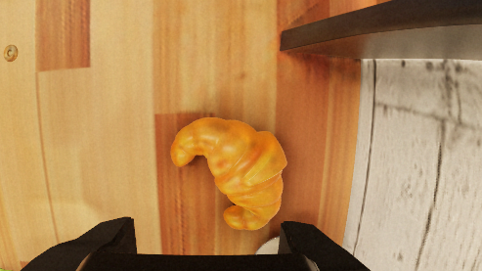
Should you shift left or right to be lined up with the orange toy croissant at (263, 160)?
Right.
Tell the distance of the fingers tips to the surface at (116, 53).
97mm.
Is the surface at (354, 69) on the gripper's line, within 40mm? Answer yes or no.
No.
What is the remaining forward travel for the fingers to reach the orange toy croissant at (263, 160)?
35mm.
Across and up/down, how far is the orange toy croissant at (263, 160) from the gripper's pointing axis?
Right by 24mm and up by 21mm.
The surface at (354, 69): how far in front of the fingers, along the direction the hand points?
65mm.
